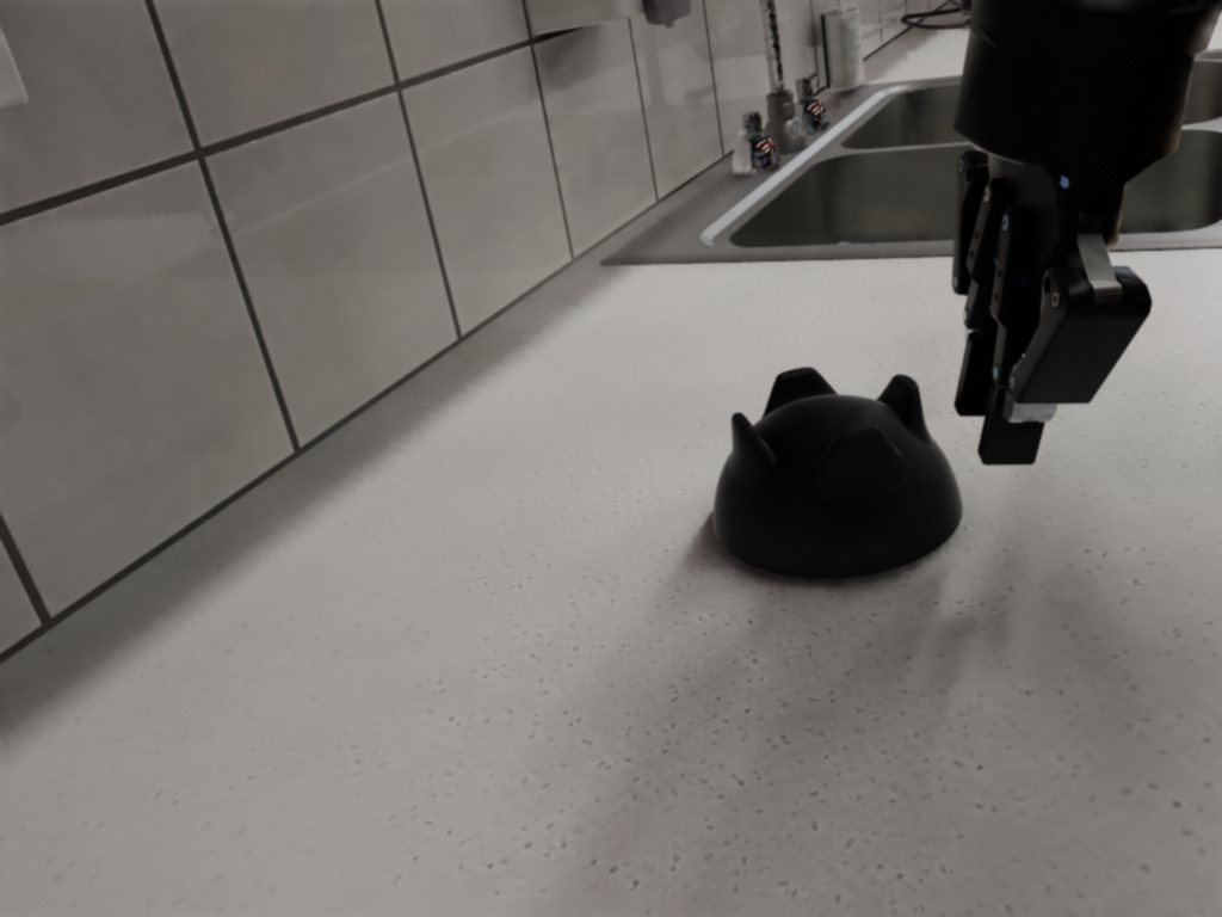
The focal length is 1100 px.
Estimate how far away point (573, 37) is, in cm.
103.0
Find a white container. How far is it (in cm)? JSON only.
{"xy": [844, 30], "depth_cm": 159.3}
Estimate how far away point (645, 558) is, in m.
0.547
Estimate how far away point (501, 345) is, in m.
0.875
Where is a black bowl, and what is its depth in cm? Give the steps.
Position in the image: (803, 493)
Opposite edges: (723, 466), (958, 485)
Span in pixels = sqrt((958 - 723)^2 + (485 - 466)^2) = 236 px
True span: about 11.1 cm
Depth = focal length * true span / span in pixels = 1100 * 11.1 / 236 = 51.7 cm
